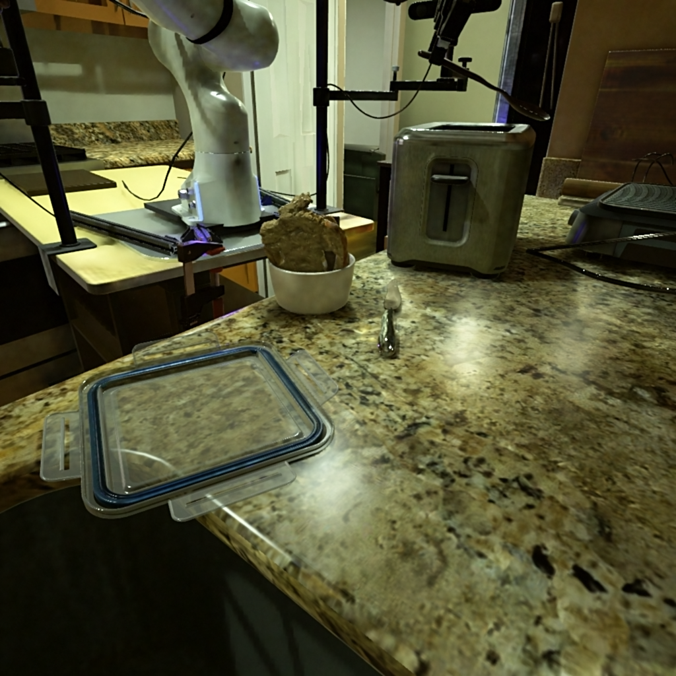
farther from viewpoint the dark utensil vs the bread slice at (304, 242) = dark utensil
farther from viewpoint the silver toaster at (466, 183) vs the clear lid = silver toaster
the dinner knife at (388, 337) / the white bowl at (298, 286) distance (inches) = 4.8
